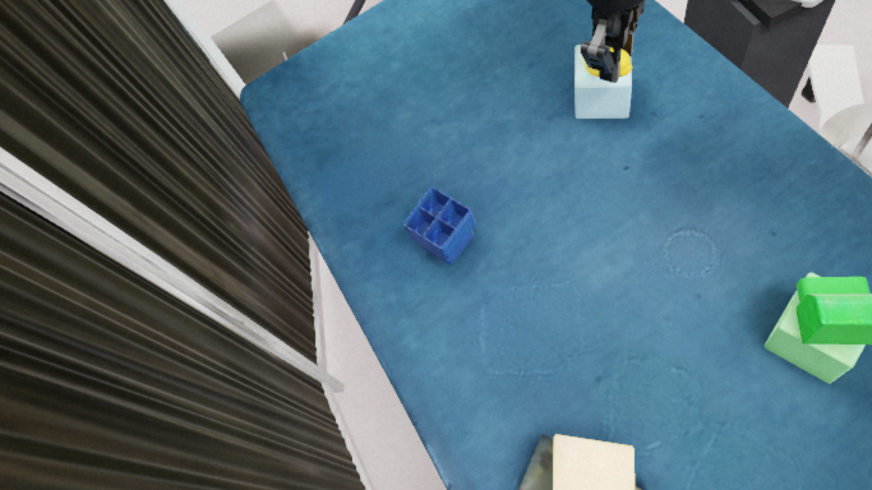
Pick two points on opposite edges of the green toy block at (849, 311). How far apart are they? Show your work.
Actual size ≈ 6.3 cm
Edges: (849, 276), (849, 344)
Size in the image = 344 - 276 = 68 px
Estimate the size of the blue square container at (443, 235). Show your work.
Actual size ≈ 8.2 cm
Edges: (416, 206), (467, 243)
Size in the image = √((467 - 416)² + (243 - 206)²) = 63 px
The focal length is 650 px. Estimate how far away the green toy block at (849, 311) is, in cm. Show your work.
Depth = focal length × actual size / size in the image = 650 × 6.3 / 68 = 60.2 cm
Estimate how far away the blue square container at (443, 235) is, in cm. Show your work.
Depth = focal length × actual size / size in the image = 650 × 8.2 / 63 = 84.6 cm
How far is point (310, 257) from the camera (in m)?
1.567
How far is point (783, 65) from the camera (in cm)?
101.4
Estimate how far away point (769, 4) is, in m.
0.875
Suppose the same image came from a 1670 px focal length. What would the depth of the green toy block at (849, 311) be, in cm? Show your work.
Depth = focal length × actual size / size in the image = 1670 × 6.3 / 68 = 154.7 cm
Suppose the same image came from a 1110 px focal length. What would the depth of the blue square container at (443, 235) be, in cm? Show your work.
Depth = focal length × actual size / size in the image = 1110 × 8.2 / 63 = 144.5 cm
